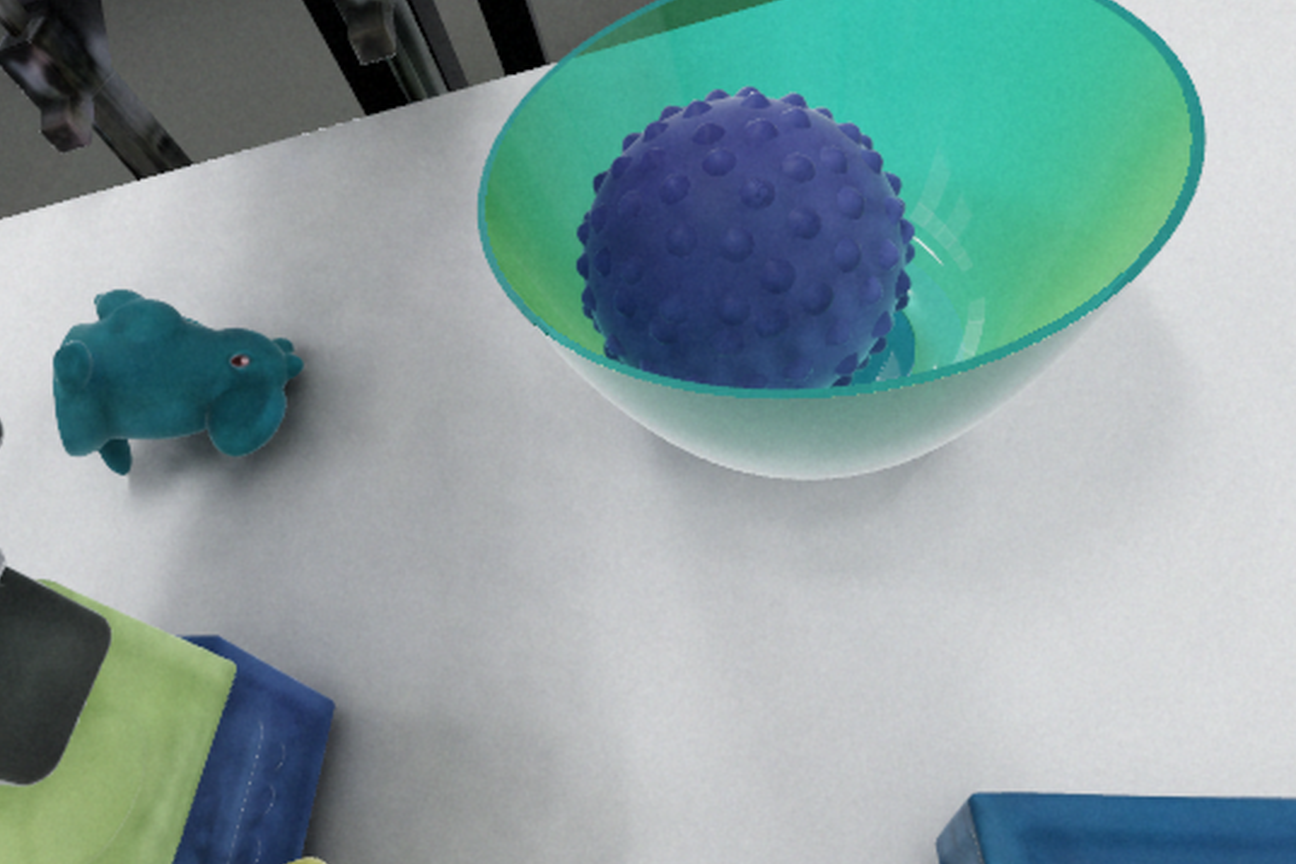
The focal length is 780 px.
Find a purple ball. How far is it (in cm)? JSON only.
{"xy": [780, 196], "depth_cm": 17.0}
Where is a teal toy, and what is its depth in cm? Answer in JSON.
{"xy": [131, 372], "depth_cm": 25.8}
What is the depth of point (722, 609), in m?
0.200
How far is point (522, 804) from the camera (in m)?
0.185
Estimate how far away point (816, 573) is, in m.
0.199
